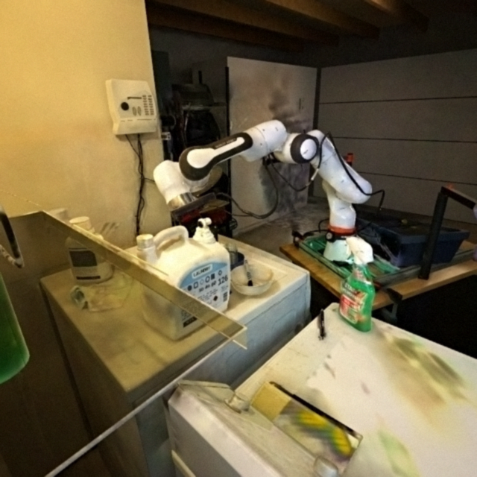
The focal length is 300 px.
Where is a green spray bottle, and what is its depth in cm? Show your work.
Position in the image: (357, 300)
Edge pixels: (340, 295), (374, 298)
Span in pixels = √((374 - 340)² + (298 - 295)²) = 34 px
True span ≈ 10.3 cm
Distance = focal length · true span / span in pixels = 300 · 10.3 / 34 = 90.9 cm
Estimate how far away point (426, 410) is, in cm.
64.4
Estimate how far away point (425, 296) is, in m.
1.385
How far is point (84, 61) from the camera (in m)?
1.103
